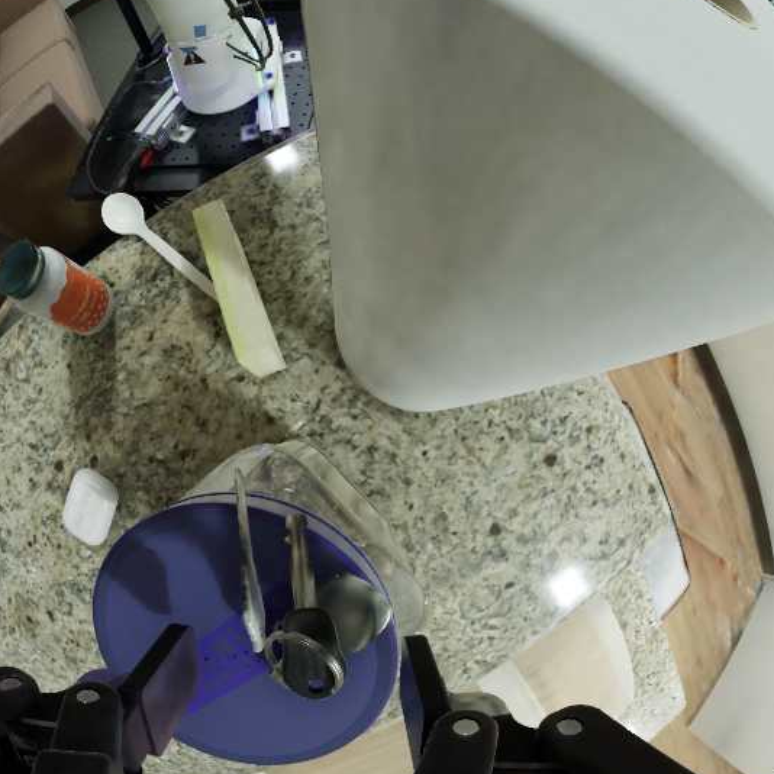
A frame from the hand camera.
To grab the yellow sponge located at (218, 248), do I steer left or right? Pretty sure it's left.
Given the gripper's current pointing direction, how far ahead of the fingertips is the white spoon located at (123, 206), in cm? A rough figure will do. That'd be 19 cm.
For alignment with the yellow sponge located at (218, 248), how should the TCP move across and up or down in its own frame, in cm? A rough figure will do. It's 7 cm left and 18 cm up.
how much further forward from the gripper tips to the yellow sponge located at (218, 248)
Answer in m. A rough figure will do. 0.13 m forward.
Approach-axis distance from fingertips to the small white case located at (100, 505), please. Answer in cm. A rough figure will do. About 17 cm along the axis.
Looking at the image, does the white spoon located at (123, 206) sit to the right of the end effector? no
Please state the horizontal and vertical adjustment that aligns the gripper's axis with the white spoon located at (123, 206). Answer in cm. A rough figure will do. It's 19 cm left and 26 cm up in the gripper's frame.
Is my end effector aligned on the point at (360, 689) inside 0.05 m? yes
